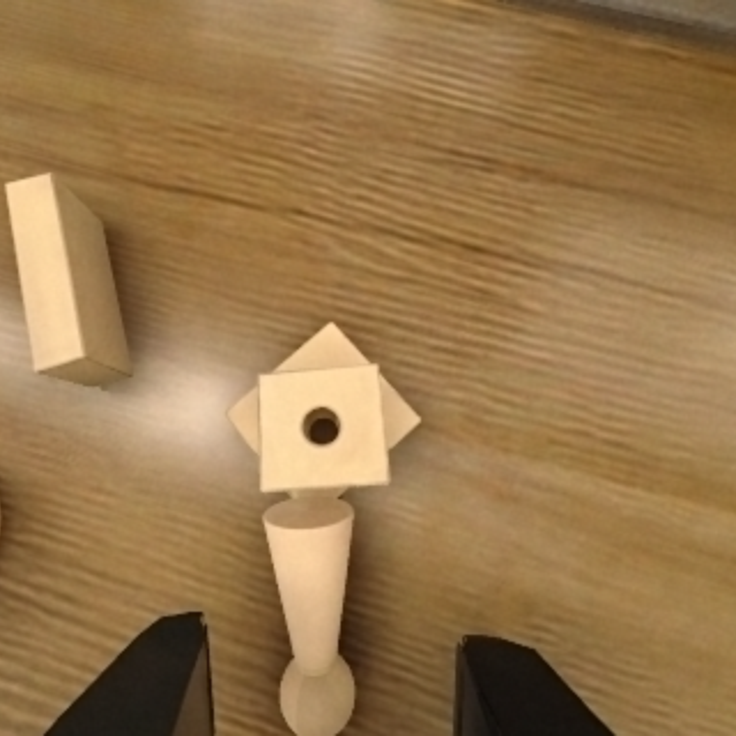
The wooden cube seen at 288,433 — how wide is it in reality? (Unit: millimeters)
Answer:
31
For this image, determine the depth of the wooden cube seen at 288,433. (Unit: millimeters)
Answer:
102
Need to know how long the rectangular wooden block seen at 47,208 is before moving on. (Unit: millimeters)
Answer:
65
